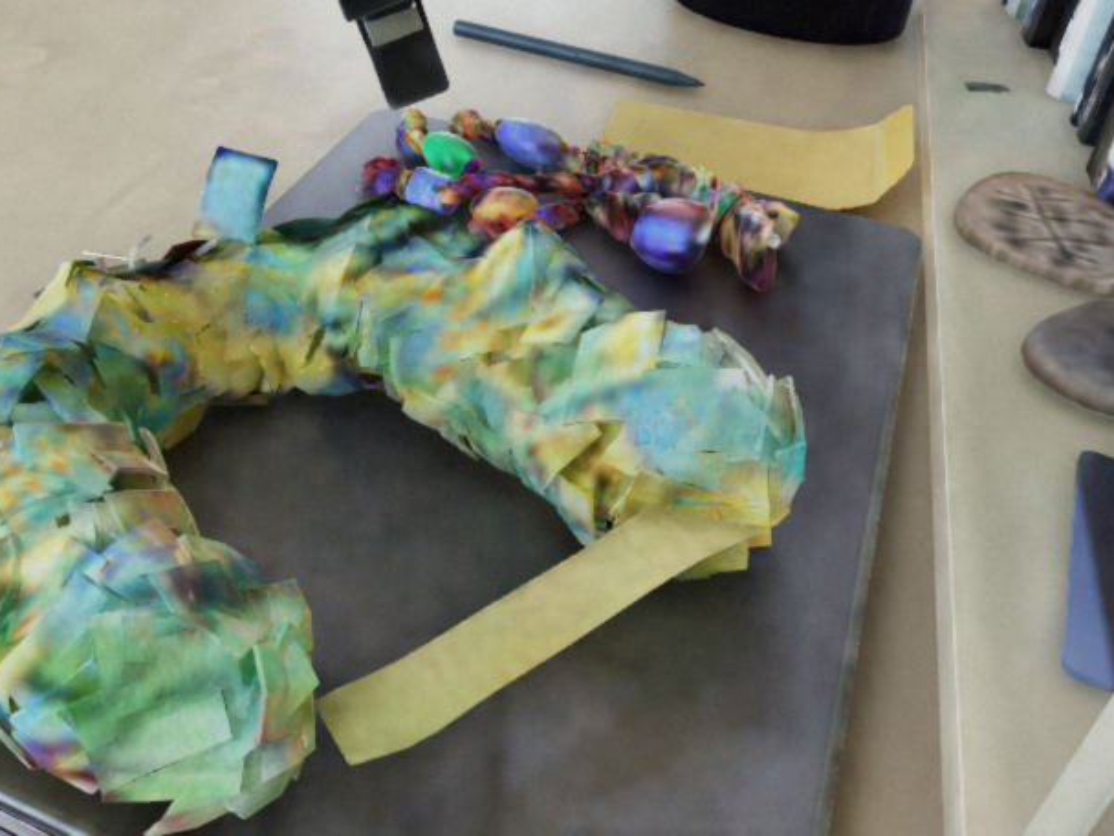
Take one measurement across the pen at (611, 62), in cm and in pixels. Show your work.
Physical span ≈ 14.4 cm
Edge pixels: (452, 25), (705, 85)
Span in pixels = √((705 − 452)² + (85 − 25)²) = 260 px
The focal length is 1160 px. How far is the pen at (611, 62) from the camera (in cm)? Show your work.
Distance from the camera = focal length × physical span ÷ span in pixels = 1160 × 14.4 ÷ 260 = 64.2 cm
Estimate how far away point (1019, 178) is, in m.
0.51
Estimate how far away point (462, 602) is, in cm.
31.0
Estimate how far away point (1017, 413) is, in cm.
38.7
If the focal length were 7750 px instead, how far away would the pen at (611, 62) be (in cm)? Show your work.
Distance from the camera = focal length × physical span ÷ span in pixels = 7750 × 14.4 ÷ 260 = 429.2 cm
